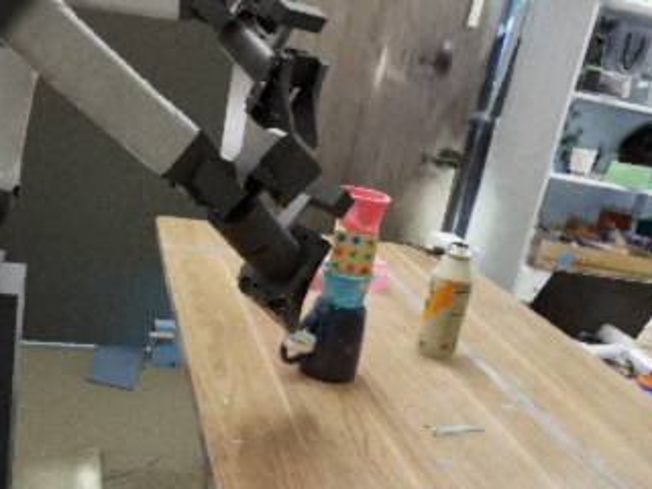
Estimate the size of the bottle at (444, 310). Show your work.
Physical size: about 18.7 cm
Endpoints: (432, 360), (461, 242)
Size in pixels = sqrt((461 - 432)^2 + (360 - 242)^2) = 122 px
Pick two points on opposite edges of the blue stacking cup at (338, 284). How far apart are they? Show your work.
Physical size: about 5.9 cm
Endpoints: (322, 281), (366, 291)
Size in pixels = sqrt((366 - 322)^2 + (291 - 281)^2) = 45 px
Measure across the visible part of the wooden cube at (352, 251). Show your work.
Physical size: about 5.7 cm
Endpoints: (348, 274), (357, 232)
Size in pixels = sqrt((357 - 348)^2 + (274 - 232)^2) = 43 px
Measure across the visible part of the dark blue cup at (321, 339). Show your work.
Physical size: about 10.8 cm
Endpoints: (314, 380), (329, 303)
Size in pixels = sqrt((329 - 314)^2 + (380 - 303)^2) = 78 px
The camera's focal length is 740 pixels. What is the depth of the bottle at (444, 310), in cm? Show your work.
Distance from the camera = focal length * physical size / size in pixels = 740 * 18.7 / 122 = 113.4 cm
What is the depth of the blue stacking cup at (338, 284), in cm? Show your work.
Distance from the camera = focal length * physical size / size in pixels = 740 * 5.9 / 45 = 97.0 cm
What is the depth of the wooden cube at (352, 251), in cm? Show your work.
Distance from the camera = focal length * physical size / size in pixels = 740 * 5.7 / 43 = 98.1 cm
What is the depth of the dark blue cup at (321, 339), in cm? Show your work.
Distance from the camera = focal length * physical size / size in pixels = 740 * 10.8 / 78 = 102.5 cm
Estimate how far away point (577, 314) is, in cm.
170.0
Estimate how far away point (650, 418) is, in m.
1.09
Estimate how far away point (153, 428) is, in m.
2.45
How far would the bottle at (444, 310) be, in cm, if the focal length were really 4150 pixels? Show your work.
Distance from the camera = focal length * physical size / size in pixels = 4150 * 18.7 / 122 = 636.1 cm
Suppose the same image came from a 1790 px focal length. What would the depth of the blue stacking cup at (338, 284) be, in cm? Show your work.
Distance from the camera = focal length * physical size / size in pixels = 1790 * 5.9 / 45 = 234.7 cm
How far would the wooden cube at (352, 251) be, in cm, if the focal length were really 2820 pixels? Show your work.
Distance from the camera = focal length * physical size / size in pixels = 2820 * 5.7 / 43 = 373.8 cm
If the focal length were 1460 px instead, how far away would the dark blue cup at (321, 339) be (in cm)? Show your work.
Distance from the camera = focal length * physical size / size in pixels = 1460 * 10.8 / 78 = 202.2 cm
